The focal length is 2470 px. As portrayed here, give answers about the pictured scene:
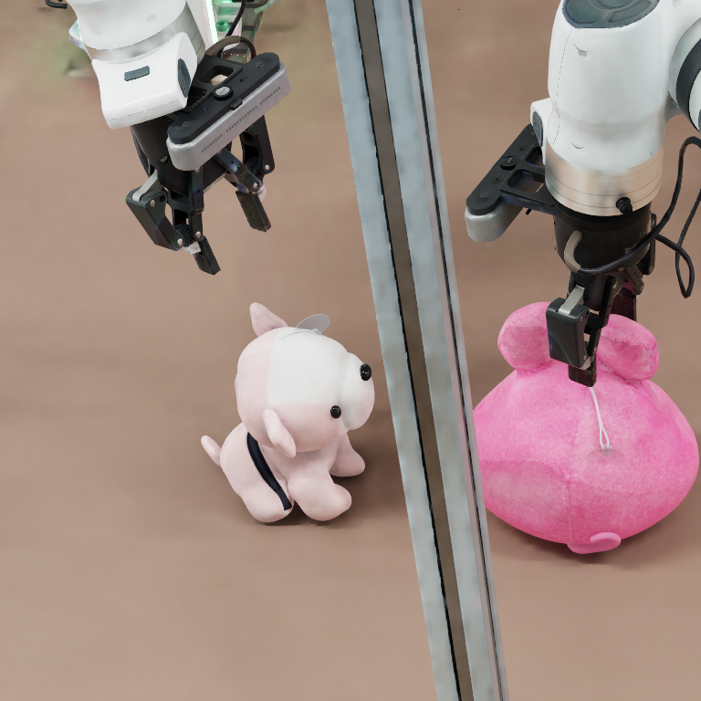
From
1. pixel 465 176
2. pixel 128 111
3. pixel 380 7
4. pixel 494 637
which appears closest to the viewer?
pixel 380 7

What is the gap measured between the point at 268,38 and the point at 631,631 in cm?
90.4

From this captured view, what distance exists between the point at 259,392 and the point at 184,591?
0.19 metres

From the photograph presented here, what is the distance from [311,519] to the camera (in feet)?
7.03

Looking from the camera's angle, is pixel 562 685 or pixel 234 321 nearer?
pixel 562 685

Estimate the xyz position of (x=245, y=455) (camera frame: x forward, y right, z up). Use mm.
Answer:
(2118, -90, -90)

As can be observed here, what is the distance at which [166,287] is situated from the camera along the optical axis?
2381 millimetres

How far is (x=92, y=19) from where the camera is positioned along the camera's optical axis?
1.91m

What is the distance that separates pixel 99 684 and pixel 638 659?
44.2 centimetres

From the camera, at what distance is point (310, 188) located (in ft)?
8.07

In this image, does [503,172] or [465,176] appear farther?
[465,176]

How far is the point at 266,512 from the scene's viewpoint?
83.83 inches

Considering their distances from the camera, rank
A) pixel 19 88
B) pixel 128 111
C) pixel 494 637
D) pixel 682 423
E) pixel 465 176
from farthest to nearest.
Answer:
1. pixel 19 88
2. pixel 465 176
3. pixel 682 423
4. pixel 128 111
5. pixel 494 637

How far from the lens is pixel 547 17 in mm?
2609

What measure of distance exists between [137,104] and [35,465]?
18.15 inches

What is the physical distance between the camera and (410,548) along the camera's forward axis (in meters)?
2.10

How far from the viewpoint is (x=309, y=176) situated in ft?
8.11

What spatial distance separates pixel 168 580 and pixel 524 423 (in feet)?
1.12

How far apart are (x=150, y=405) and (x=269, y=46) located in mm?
534

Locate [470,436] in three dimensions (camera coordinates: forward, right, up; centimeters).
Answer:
(150.7, 7.3, -5.3)

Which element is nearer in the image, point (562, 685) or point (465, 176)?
point (562, 685)

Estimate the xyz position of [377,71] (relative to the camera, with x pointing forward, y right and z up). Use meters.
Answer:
(1.284, 0.014, 0.145)

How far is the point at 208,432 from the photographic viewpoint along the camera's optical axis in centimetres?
223.4
